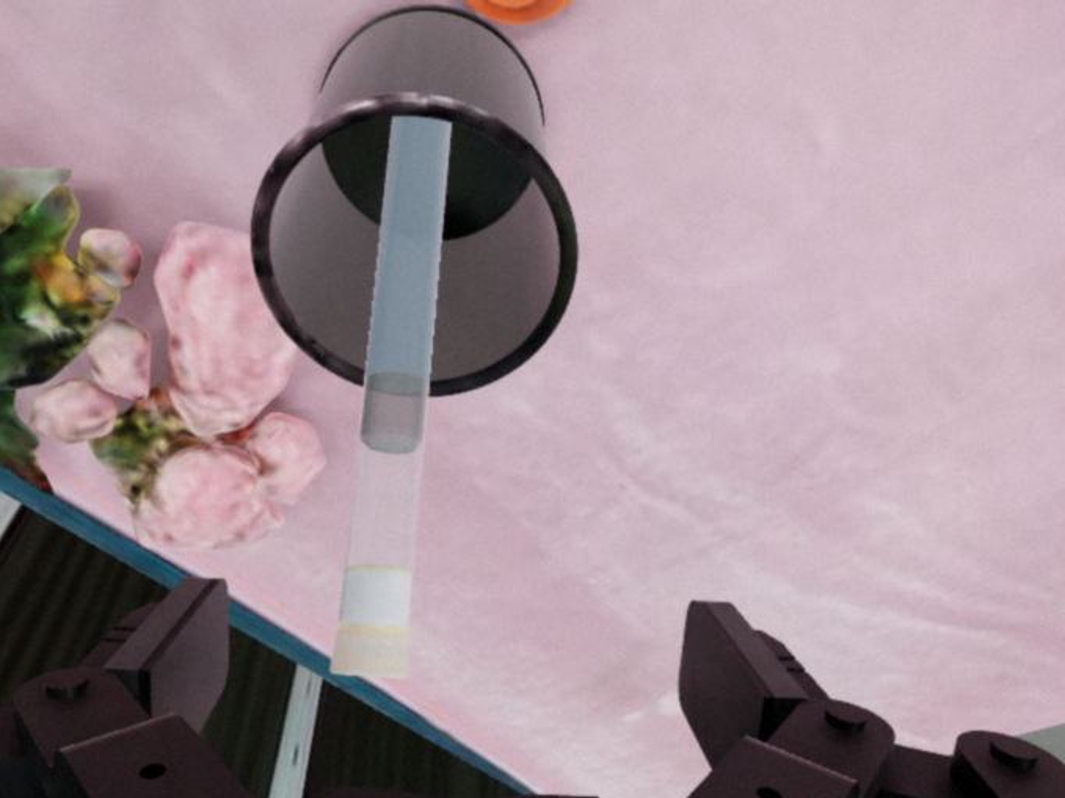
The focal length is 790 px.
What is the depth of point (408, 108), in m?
0.190
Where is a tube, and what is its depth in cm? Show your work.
Pixel: (407, 362)
Opposite edges: (365, 367), (431, 372)
Apparent span = sqrt((431 - 365)**2 + (372 - 367)**2) = 66 px
Actual span ~ 1.9 cm
Distance = focal length * actual span / apparent span = 790 * 1.9 / 66 = 22.7 cm
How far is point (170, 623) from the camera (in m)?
0.123
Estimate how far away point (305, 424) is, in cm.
35.1
